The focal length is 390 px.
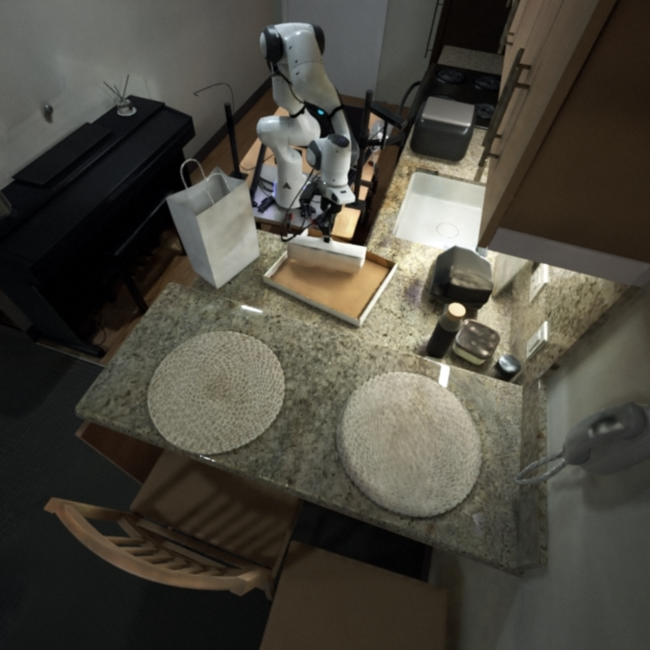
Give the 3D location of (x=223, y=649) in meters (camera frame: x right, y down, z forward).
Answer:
(-0.394, 1.265, 1.533)

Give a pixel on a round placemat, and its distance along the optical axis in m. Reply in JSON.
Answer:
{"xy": [430, 467], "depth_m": 1.010}

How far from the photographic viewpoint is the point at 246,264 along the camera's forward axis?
5.068 ft

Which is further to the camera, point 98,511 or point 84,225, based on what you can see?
point 84,225

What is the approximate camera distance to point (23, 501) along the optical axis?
70.98 inches

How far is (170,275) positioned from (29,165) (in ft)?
3.071

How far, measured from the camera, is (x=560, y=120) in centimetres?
59.3

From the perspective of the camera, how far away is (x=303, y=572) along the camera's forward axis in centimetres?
112.9

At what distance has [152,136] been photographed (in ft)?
7.324

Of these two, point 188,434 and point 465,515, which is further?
point 188,434

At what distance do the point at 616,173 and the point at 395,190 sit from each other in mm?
1324

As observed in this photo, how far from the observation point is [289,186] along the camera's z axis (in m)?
1.760

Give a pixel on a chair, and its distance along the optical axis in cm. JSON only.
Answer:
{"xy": [195, 501], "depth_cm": 122.3}

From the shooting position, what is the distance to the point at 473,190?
1999 mm

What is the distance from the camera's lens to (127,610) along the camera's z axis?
1.588 metres

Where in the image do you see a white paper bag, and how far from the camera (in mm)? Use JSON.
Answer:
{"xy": [230, 235], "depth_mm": 1366}

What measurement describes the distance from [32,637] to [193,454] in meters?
1.297

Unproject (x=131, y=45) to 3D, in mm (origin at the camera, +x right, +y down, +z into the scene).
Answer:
(-1152, -1662, 2338)

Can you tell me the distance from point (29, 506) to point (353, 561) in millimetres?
1573

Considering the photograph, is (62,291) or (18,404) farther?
(62,291)
